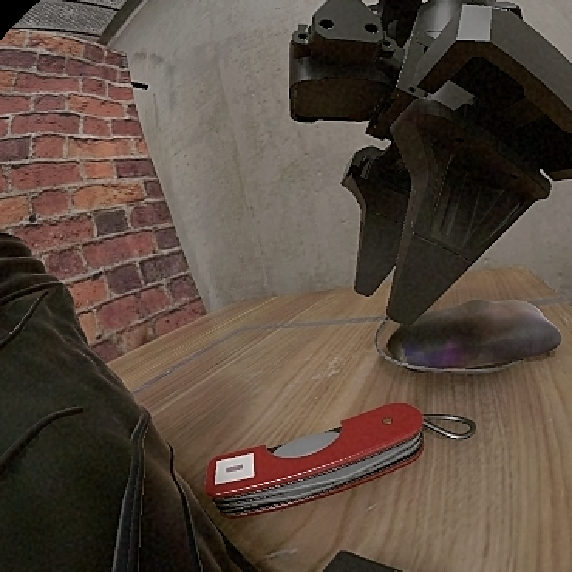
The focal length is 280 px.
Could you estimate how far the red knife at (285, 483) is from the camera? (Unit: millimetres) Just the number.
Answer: 102
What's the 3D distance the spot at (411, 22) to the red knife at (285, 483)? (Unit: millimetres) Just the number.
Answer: 290
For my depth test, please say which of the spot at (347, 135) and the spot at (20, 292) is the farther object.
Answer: spot at (347, 135)
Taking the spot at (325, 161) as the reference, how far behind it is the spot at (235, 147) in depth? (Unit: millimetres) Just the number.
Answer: 116
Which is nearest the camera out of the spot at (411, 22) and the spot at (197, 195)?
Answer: spot at (411, 22)
